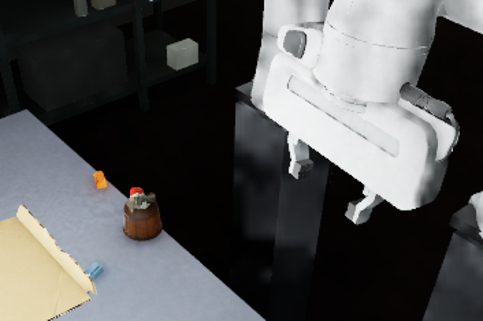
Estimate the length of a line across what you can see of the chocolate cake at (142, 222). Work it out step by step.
Actual size: about 7.7 cm
Edge pixels: (142, 189), (142, 241)
Size in the image = 241 - 189 = 52 px
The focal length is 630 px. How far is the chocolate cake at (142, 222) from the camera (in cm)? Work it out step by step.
Distance from the camera = focal length * actual size / size in the image = 630 * 7.7 / 52 = 93.3 cm
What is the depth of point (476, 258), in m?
0.923
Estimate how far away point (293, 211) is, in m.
1.317
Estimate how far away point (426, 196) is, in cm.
52.2
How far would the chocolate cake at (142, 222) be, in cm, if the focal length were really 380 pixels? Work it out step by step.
Distance from the camera = focal length * actual size / size in the image = 380 * 7.7 / 52 = 56.3 cm
